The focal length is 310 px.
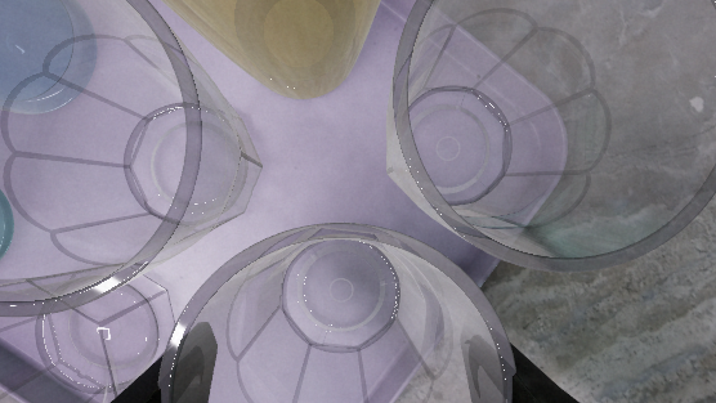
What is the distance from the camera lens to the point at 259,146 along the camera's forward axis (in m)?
0.16

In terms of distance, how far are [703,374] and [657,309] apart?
1.83 inches

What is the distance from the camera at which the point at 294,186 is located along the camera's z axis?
0.16 metres

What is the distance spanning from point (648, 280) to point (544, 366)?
7.4cm

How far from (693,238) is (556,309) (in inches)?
3.33

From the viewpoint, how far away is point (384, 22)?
0.16 m

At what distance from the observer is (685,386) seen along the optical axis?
0.18m

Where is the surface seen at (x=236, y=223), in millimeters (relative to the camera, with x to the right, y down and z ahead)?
(-64, 11, 158)

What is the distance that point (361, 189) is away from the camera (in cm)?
16.2

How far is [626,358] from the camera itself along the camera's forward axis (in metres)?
0.18

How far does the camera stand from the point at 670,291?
6.96 inches

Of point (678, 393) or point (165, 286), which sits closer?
point (165, 286)

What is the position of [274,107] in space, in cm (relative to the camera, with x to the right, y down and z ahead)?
(-4.3, -4.8, 15.8)

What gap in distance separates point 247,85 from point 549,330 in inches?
8.12

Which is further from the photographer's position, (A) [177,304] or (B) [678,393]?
(B) [678,393]

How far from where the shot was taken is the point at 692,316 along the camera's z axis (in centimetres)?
17.8
